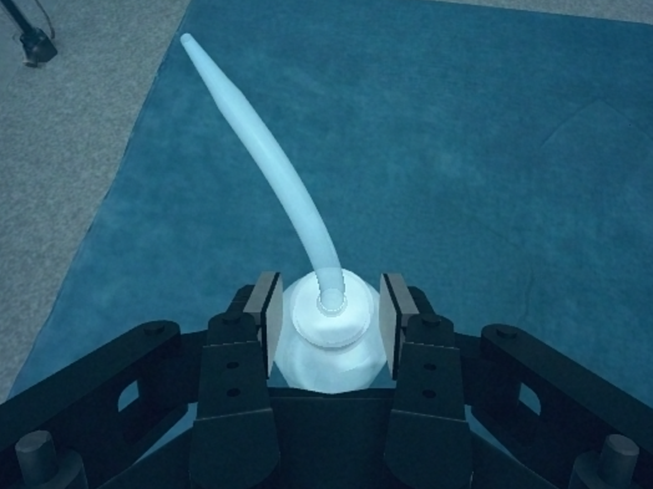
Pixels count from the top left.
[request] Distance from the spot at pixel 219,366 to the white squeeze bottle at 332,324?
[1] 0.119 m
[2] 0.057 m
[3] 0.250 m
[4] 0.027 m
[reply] [2]
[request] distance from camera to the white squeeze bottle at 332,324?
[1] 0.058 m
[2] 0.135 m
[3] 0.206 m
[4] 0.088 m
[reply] [2]
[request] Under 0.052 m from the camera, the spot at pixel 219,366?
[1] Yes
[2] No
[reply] [2]
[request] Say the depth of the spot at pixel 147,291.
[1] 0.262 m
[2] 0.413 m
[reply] [2]
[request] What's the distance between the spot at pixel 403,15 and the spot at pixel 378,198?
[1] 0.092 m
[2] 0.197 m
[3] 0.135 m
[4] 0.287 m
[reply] [4]
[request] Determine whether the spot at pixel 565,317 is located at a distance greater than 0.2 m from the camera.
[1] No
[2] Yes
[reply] [2]
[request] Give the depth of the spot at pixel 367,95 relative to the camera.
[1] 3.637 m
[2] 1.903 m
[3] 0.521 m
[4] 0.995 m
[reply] [3]
